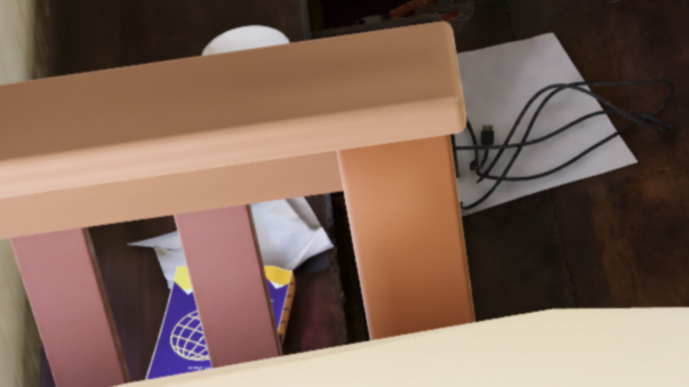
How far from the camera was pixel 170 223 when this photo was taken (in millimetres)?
2138

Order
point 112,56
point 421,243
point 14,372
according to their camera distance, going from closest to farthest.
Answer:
point 421,243
point 14,372
point 112,56

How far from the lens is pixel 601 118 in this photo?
256.5cm

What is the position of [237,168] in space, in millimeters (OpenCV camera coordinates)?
(-50, -12, 1064)

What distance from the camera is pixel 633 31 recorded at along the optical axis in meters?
2.685

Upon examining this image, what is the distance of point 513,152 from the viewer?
2.537 metres

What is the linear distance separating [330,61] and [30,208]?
15.9cm

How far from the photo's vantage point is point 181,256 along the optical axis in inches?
82.22

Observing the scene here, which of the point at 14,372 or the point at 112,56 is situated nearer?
the point at 14,372

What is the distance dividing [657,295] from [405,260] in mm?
1291

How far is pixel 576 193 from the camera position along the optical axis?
2479mm

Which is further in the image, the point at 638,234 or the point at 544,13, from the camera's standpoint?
the point at 544,13

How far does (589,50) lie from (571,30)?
4.5cm

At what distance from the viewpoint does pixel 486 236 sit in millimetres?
2444

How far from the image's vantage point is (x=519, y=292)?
7.787 feet

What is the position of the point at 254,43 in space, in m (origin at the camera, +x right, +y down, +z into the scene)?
(-0.086, -0.143, 2.177)

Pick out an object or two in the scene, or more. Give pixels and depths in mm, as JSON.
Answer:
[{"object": "black cable", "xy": [489, 142], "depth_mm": 2544}]

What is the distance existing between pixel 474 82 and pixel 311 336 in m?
0.708
